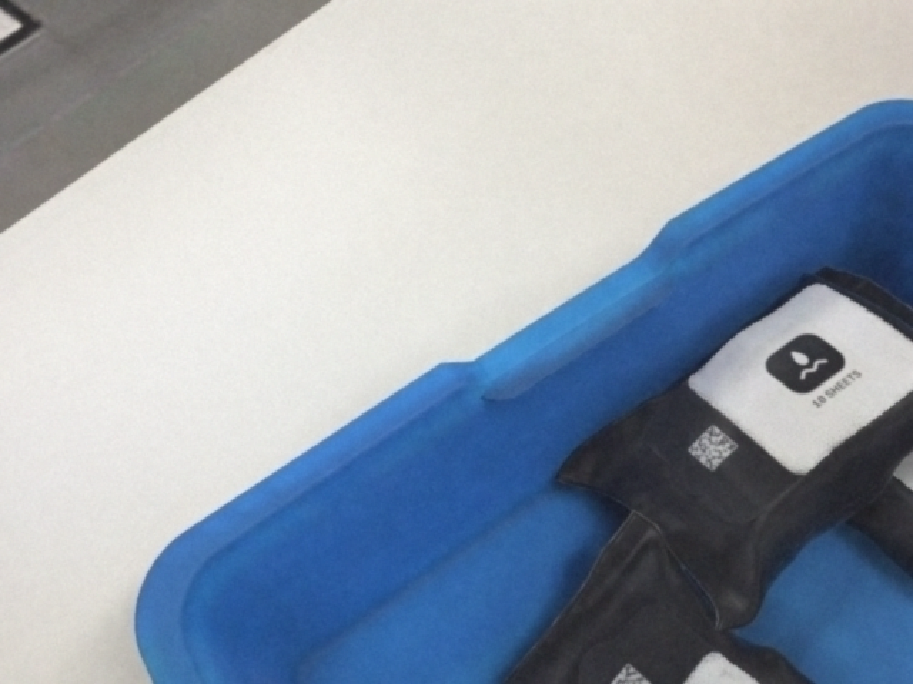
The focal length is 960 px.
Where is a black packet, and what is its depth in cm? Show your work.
Pixel: (735, 515)
Edges: (699, 361), (854, 513)
Span in the image = √((854 - 699)² + (513 - 361)²) = 217 px
Actual span ≈ 7.1 cm
Depth = focal length × actual span / span in the image = 960 × 7.1 / 217 = 31.4 cm
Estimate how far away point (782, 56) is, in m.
0.46
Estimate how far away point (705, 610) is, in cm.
29.8
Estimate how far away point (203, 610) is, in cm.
26.2
